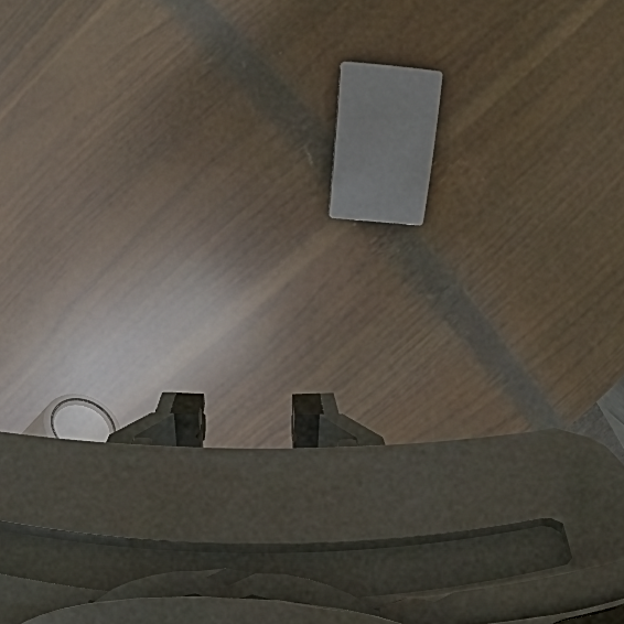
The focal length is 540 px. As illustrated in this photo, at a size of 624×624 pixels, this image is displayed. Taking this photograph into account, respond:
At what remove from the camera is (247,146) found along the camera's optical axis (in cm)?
26.9

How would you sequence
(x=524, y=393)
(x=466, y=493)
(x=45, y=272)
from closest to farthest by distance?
(x=466, y=493)
(x=45, y=272)
(x=524, y=393)

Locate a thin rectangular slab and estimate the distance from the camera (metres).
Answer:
(397,125), 0.266 metres

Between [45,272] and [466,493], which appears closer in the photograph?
[466,493]

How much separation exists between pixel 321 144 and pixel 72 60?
0.141 meters

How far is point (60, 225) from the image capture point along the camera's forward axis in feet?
0.897

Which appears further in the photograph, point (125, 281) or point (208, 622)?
point (125, 281)

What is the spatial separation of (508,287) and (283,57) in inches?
7.21

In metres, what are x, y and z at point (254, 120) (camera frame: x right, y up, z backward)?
(-0.029, 0.097, -0.265)

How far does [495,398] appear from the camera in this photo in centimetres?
33.6

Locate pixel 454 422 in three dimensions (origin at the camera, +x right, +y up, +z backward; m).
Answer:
(0.092, -0.072, -0.339)

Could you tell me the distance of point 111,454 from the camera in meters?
0.131

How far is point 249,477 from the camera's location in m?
0.128

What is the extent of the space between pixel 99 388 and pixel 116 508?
0.700ft

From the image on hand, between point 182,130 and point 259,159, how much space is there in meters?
0.043

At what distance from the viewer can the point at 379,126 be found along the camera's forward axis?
0.265 meters

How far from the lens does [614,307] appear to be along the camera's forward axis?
12.75 inches

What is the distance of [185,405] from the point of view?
17.7 cm
